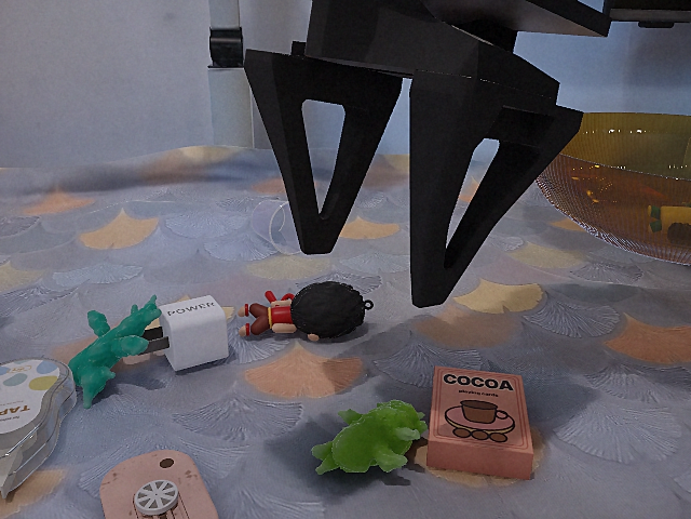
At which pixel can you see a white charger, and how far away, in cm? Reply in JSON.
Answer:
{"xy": [178, 328], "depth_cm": 29.1}

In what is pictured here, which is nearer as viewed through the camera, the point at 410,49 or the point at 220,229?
the point at 410,49

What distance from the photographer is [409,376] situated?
0.302 meters

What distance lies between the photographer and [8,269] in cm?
41.2

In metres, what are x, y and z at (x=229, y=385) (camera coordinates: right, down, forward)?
(-0.056, 0.061, 0.294)

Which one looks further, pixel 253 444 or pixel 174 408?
pixel 174 408

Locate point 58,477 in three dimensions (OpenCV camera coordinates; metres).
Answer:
(-0.110, 0.084, 0.233)

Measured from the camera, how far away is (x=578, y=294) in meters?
0.382

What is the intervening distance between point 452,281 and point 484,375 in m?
0.087

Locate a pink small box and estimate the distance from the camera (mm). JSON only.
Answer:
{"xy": [488, 407], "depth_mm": 257}

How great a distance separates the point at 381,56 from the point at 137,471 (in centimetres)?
17.2

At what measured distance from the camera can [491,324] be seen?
0.351 metres

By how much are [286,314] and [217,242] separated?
0.142 metres

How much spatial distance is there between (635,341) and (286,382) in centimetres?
19.3

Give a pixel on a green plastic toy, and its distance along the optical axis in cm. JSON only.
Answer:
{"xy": [373, 433], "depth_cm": 23.4}

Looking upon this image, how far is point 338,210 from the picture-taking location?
24.6 centimetres

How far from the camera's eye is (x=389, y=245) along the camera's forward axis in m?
0.464

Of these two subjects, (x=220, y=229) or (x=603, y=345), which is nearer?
(x=603, y=345)

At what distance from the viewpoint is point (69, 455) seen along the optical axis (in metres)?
0.245

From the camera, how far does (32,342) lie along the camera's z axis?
0.323m
